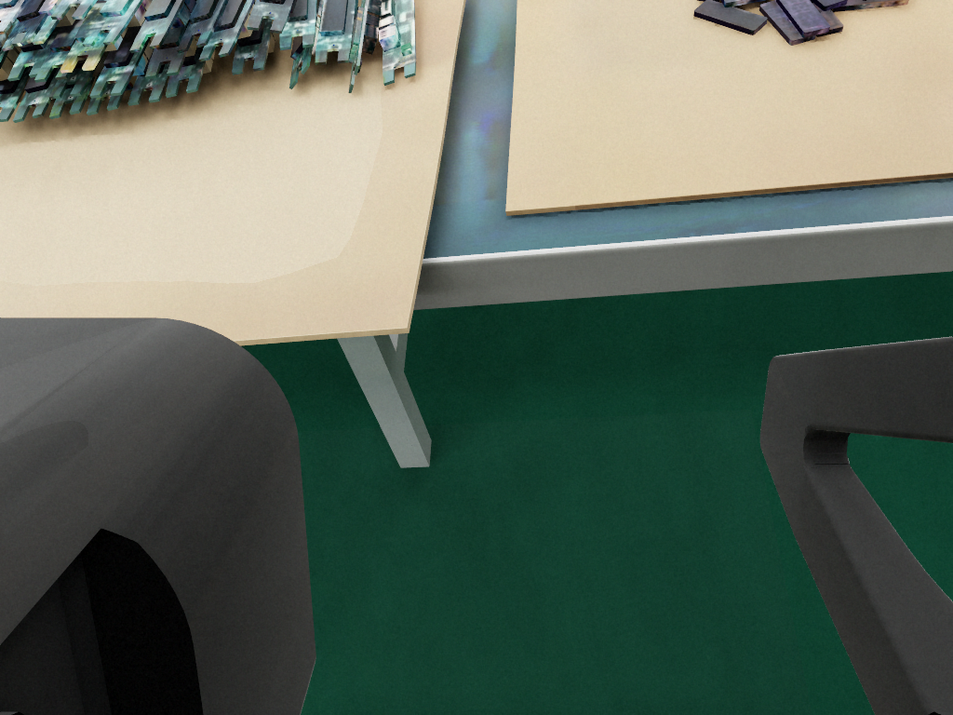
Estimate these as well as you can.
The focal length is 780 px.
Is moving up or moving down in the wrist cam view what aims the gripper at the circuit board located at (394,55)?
up
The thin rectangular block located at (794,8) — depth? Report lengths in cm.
30.3
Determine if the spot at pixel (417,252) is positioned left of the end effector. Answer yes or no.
Yes.
